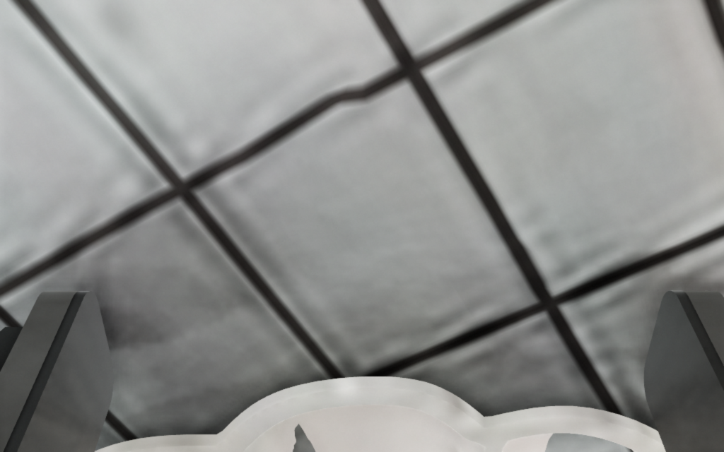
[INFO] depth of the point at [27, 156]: 11.9 centimetres
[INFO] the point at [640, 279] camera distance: 13.5 centimetres
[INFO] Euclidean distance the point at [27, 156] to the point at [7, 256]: 1.8 centimetres
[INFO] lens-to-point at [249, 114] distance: 11.8 centimetres
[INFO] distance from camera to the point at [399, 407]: 15.0 centimetres
